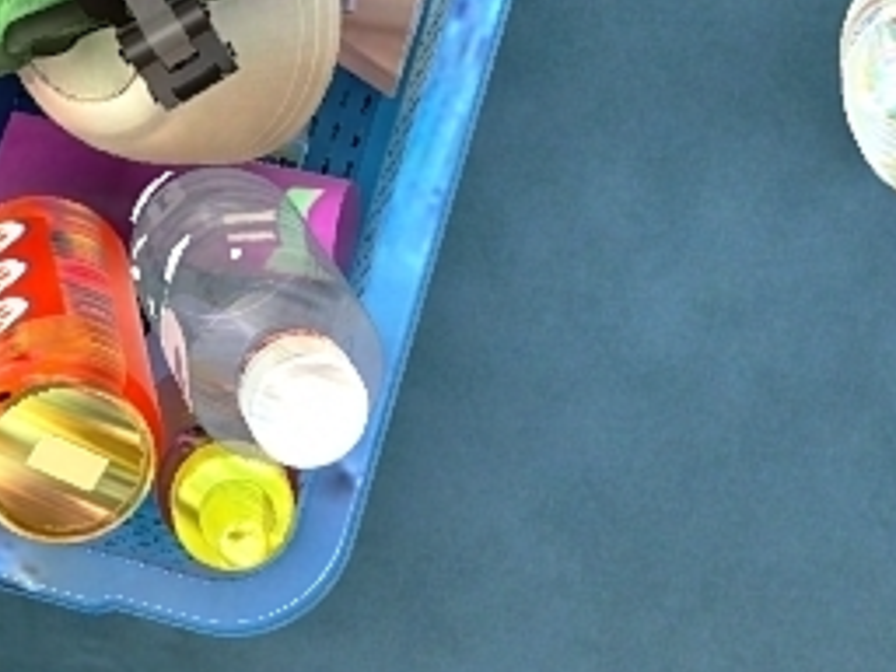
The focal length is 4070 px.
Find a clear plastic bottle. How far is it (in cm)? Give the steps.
Position in the image: (204, 253)
Edges: (164, 352), (331, 259)
Size in pixels = √((331 - 164)² + (352 - 259)²) = 191 px
Physical size ≈ 5.7 cm
Distance from the camera = focal length · physical size / size in pixels = 4070 · 5.7 / 191 = 121.5 cm
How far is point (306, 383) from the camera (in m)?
1.159
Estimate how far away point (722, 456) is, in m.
1.356
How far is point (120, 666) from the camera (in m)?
1.342
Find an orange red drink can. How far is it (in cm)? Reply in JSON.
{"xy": [68, 351], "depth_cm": 122.3}
